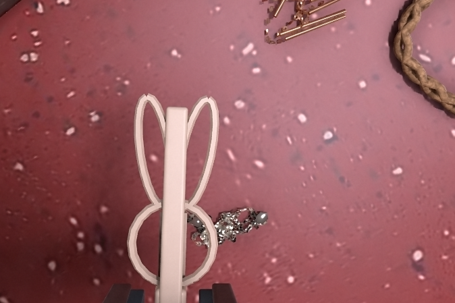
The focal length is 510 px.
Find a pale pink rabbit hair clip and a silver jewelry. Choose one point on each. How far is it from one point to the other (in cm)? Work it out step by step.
Pale pink rabbit hair clip: pixel (176, 136), depth ≈ 10.9 cm
Silver jewelry: pixel (259, 218), depth ≈ 19.1 cm
Offset in the image plane ≈ 4.4 cm
Depth offset = 19.1 − 10.9 = 8.2 cm
Distance = √(offset in the image plane² + depth offset²) = √(4.4² + 8.2²) = 9.3 cm
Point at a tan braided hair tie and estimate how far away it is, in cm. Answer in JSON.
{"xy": [440, 93], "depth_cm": 18.4}
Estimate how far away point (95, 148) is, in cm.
19.2
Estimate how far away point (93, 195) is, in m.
0.19
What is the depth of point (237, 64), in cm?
19.0
